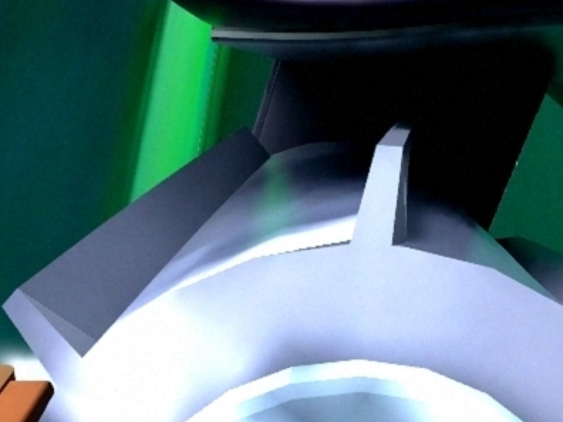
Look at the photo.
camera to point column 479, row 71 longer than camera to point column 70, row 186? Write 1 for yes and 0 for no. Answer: 0
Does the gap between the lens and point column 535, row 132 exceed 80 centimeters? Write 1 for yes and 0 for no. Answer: 0
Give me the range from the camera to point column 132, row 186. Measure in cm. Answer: 53.0 centimeters
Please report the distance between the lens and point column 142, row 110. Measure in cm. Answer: 58.5 centimeters
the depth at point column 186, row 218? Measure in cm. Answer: 6.8 centimeters
